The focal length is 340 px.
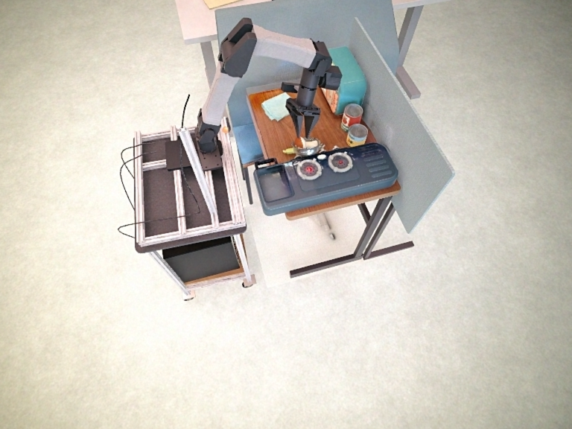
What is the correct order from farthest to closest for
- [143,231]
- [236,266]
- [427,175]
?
[236,266], [143,231], [427,175]

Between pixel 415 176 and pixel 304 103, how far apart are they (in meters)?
0.415

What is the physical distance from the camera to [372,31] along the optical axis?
1467 millimetres

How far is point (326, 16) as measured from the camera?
1.424 metres

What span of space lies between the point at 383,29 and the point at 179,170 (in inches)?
41.69

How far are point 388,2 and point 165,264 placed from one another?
55.90 inches

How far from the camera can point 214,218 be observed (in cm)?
109.9

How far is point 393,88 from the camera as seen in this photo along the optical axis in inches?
41.92

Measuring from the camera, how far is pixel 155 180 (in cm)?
120.9

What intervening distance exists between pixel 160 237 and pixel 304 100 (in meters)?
0.630

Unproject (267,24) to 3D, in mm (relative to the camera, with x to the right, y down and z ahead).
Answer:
(-77, -775, 1388)

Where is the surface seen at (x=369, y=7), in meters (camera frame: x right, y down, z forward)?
(0.353, -0.879, 1.449)

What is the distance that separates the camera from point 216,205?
45.76 inches

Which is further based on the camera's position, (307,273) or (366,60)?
(307,273)

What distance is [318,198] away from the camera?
1091mm

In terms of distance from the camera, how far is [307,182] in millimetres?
1109

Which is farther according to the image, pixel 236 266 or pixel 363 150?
pixel 236 266
